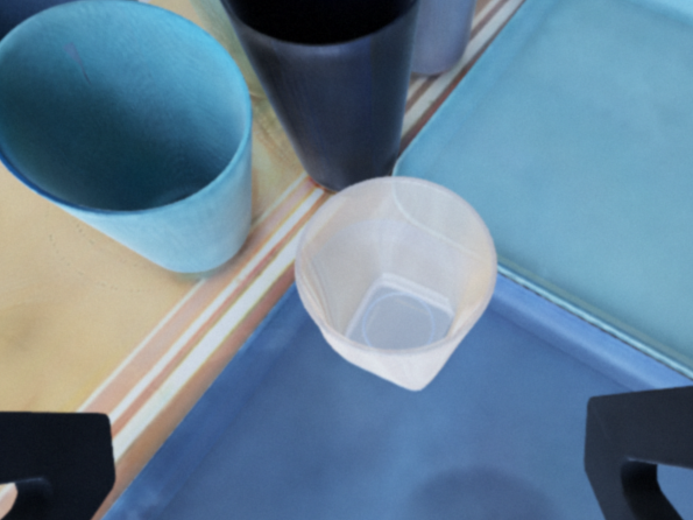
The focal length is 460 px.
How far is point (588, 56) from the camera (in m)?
0.303
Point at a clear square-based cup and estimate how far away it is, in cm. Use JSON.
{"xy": [380, 265], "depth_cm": 22.1}
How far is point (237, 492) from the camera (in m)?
0.202
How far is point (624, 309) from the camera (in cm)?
23.7
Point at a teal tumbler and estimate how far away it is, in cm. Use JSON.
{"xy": [127, 174], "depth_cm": 22.0}
